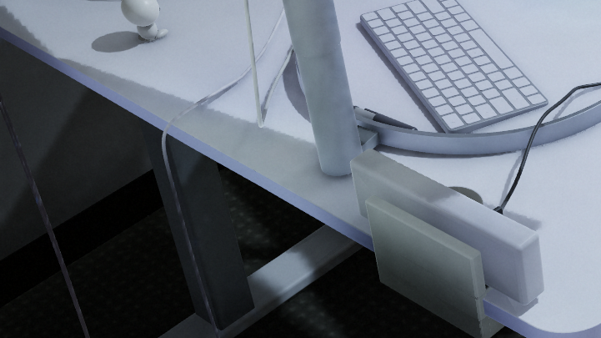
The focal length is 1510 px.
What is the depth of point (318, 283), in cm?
284.2
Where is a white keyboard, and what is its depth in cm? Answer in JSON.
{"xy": [439, 76], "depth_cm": 162.9}
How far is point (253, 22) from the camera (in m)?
1.804
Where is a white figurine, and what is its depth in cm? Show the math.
Position in the image: (147, 8)
Endpoints: (130, 23), (158, 5)
Span in pixels = √((158 − 130)² + (23 − 5)²) = 33 px
Physical span ≈ 3.8 cm
Distance = focal length × physical span / span in pixels = 1510 × 3.8 / 33 = 173.9 cm
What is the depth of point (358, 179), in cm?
141.3
